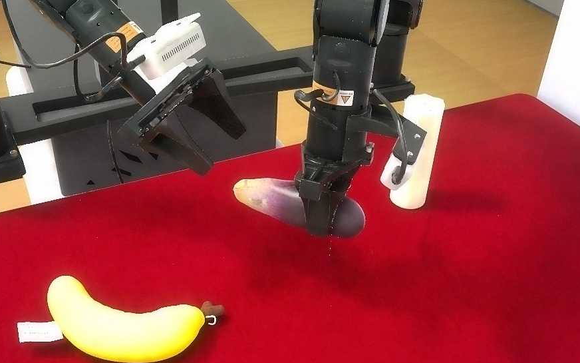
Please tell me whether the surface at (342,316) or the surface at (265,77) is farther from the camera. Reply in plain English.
Seen from the camera, of the surface at (342,316) and the surface at (265,77) the further one is the surface at (265,77).
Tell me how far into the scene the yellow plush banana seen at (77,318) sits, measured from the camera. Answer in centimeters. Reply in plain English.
The z-distance from the camera to the yellow plush banana seen at (77,318) is 68.3 cm.
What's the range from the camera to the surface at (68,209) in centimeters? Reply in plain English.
Looking through the camera, the surface at (68,209) is about 89.5 cm away.
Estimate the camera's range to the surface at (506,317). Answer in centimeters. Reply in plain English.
The scene depth at the surface at (506,317) is 77.1 cm.
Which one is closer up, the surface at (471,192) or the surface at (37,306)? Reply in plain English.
Between the surface at (471,192) and the surface at (37,306), the one closer to the camera is the surface at (37,306).
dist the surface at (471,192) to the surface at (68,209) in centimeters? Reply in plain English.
Straight-line distance, the surface at (471,192) to the surface at (68,209): 55.4 cm.
